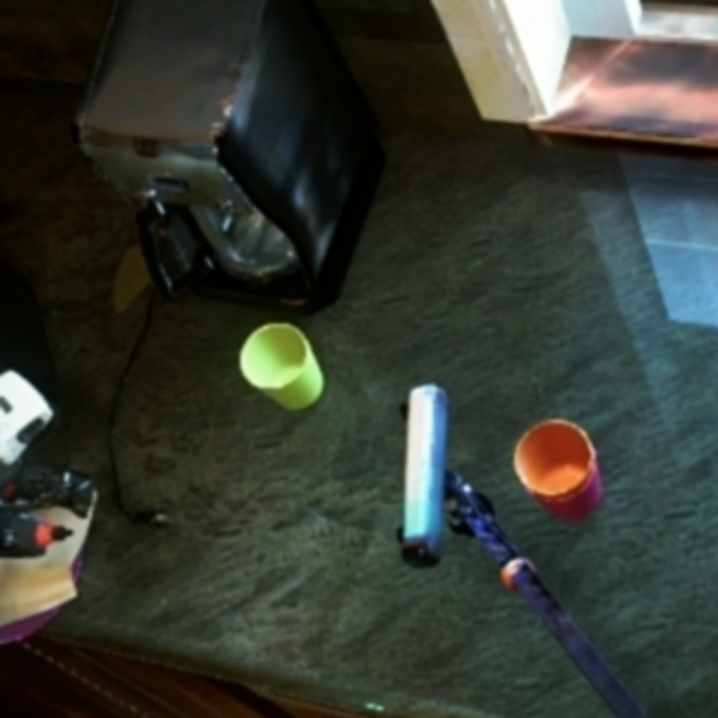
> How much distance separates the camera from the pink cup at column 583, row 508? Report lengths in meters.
1.72
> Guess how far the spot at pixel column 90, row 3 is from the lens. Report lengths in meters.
1.95
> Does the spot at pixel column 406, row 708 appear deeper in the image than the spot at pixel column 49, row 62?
no
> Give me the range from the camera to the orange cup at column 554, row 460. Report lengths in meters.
1.75
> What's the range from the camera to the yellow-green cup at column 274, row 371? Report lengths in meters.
1.92
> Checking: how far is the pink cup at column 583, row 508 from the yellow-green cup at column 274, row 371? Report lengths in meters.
0.40
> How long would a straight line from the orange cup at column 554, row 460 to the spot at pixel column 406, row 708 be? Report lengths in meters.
0.29
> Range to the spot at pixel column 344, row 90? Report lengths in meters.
1.89
